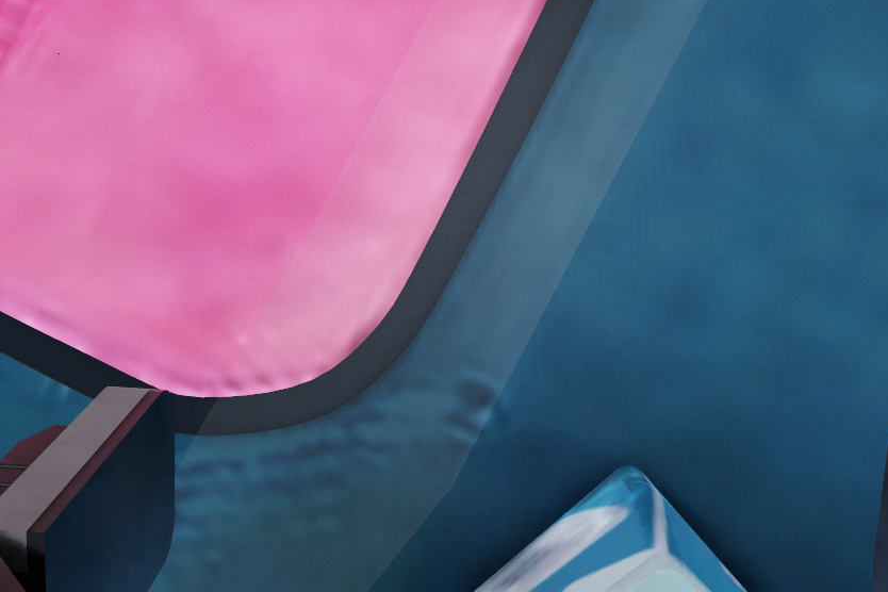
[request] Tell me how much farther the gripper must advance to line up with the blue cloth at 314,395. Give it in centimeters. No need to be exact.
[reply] 9 centimeters
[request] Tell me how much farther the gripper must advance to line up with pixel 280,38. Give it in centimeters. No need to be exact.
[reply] 12 centimeters
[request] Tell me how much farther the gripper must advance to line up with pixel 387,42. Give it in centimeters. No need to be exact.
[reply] 12 centimeters
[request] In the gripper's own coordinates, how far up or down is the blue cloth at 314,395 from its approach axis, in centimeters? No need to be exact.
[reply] down 3 centimeters
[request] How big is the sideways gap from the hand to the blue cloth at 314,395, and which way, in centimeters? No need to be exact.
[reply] left 5 centimeters
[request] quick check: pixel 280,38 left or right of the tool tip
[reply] left
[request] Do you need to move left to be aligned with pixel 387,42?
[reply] yep
